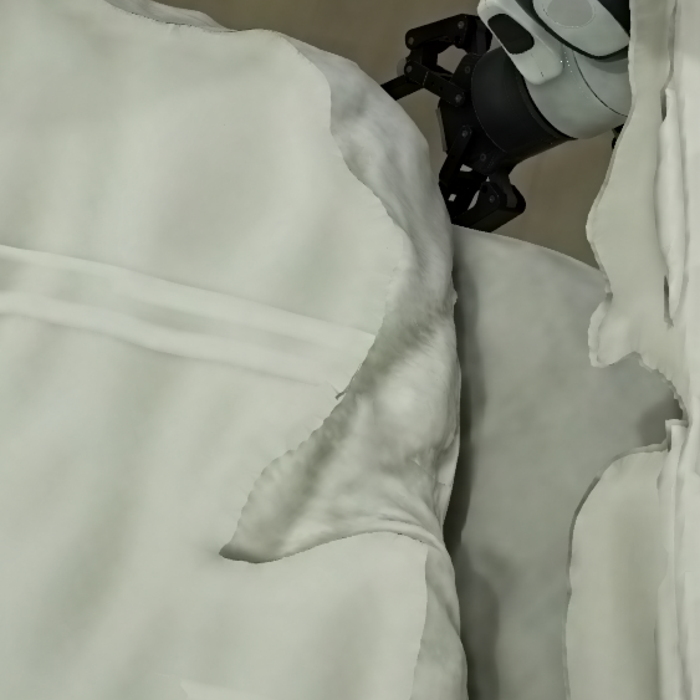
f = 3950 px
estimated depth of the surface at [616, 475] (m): 2.28
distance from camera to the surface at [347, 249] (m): 2.42
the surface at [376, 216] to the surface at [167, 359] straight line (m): 0.17
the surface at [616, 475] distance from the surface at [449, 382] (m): 0.17
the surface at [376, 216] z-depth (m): 2.44
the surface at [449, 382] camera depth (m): 2.42
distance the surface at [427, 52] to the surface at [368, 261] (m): 0.32
